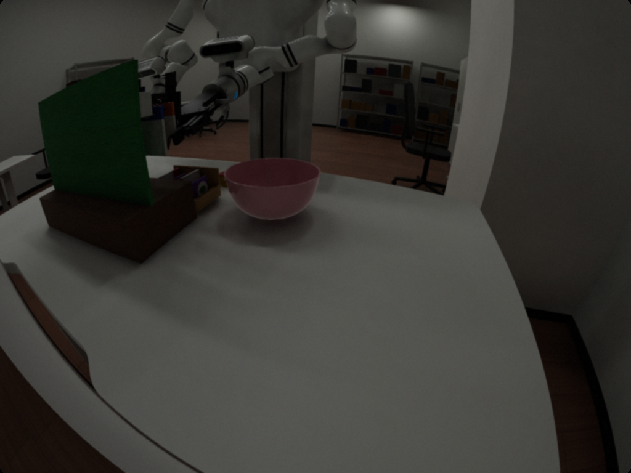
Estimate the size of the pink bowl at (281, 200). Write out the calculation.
True span ≈ 12.7 cm
Opposite edges: (227, 189), (316, 189)
Span in the image = 316 - 227 = 89 px
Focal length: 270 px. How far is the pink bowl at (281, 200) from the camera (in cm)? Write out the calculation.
Depth = focal length × true span / span in the image = 270 × 12.7 / 89 = 38.5 cm
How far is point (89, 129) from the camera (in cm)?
26.8
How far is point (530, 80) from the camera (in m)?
0.69
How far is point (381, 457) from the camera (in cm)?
13.8
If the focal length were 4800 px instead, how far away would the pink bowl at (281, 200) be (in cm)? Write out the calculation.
Depth = focal length × true span / span in the image = 4800 × 12.7 / 89 = 684.9 cm
